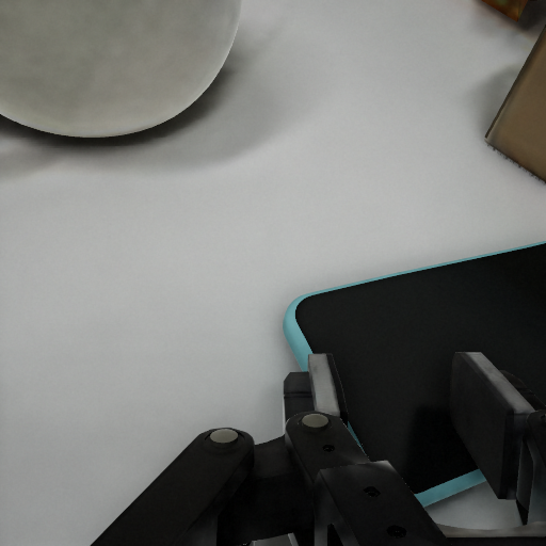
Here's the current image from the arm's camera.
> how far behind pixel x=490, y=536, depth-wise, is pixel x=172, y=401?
78 mm.
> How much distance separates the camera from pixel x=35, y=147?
225 mm.
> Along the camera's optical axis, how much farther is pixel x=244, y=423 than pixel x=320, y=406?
37 mm.
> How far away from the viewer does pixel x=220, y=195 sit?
225 mm.
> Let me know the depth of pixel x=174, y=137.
242 mm.
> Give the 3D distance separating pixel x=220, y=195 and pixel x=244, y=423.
92 mm.
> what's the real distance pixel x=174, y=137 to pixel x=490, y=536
193 mm.
